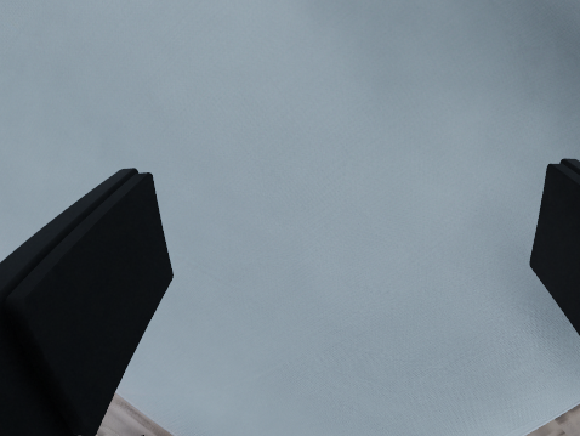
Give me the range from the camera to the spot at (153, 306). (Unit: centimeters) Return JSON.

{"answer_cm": 7.3}

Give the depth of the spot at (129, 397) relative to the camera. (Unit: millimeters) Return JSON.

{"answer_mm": 378}

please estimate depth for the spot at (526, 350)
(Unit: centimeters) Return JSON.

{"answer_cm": 29.9}

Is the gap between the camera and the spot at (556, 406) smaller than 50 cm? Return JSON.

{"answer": true}

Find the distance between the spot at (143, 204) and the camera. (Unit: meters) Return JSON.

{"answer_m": 0.072}

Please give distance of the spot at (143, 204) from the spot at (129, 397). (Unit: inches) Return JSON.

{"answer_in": 14.9}

